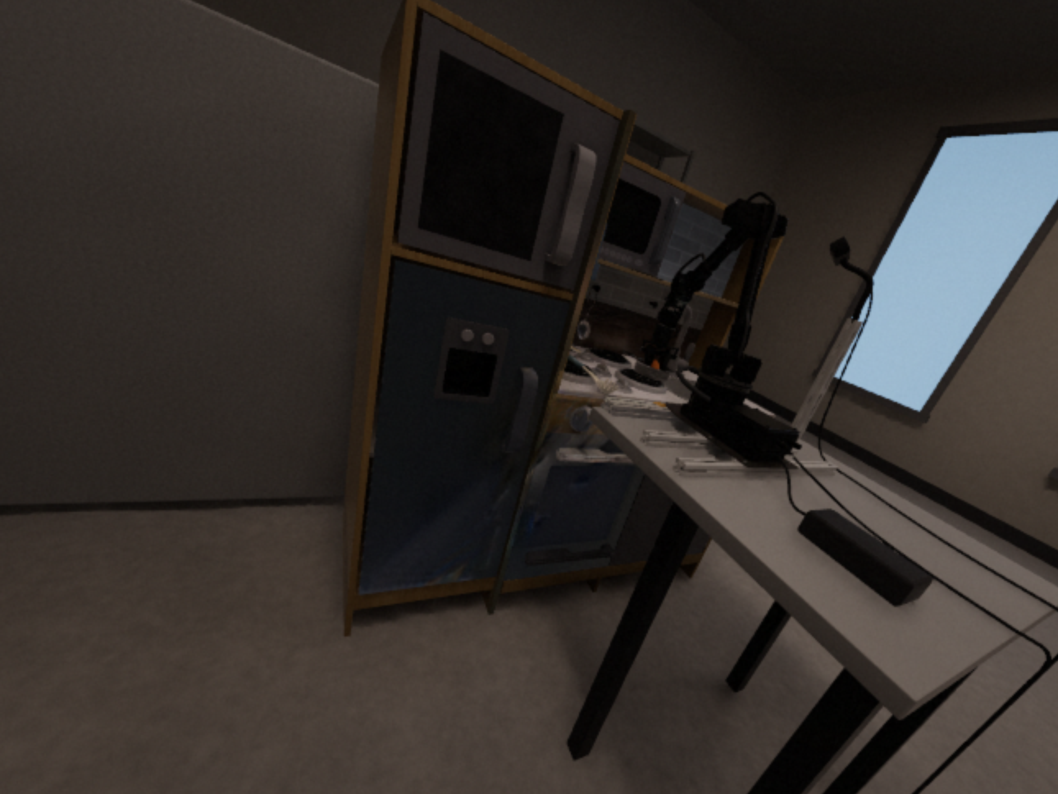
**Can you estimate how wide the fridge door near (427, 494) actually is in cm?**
28.9

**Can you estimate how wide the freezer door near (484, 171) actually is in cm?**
28.5

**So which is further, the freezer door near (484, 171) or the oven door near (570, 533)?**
oven door

